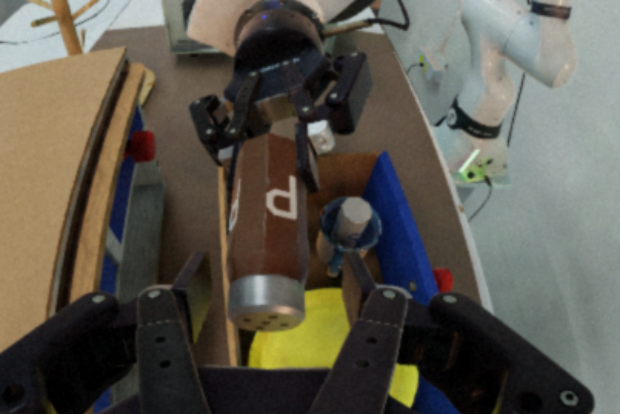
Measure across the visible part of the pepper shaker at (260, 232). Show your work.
Actual size ≈ 3.4 cm
Endpoints: (229, 232), (307, 232)
Size in the image = 307 − 229 = 78 px
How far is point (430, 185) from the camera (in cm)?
54.9
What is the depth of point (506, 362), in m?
0.061
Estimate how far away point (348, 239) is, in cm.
40.4
